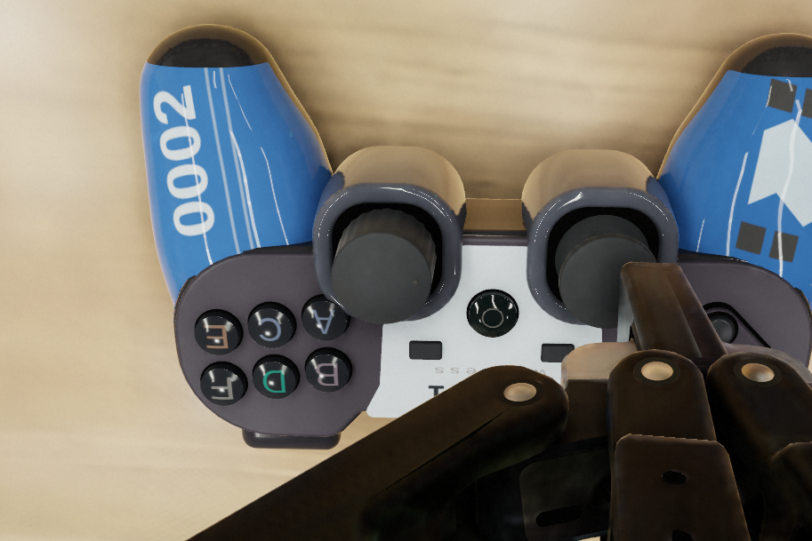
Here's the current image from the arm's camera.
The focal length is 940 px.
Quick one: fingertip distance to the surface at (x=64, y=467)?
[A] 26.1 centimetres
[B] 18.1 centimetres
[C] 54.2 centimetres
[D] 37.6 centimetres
B
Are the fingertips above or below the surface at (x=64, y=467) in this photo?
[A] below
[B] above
B
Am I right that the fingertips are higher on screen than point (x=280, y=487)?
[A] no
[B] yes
B
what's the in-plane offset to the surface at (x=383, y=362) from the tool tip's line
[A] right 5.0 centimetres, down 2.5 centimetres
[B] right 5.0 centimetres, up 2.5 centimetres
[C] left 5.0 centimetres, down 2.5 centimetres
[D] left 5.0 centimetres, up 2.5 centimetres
C
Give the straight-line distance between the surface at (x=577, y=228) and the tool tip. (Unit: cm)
2.6 centimetres
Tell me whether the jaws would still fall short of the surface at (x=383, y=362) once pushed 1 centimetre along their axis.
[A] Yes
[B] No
A
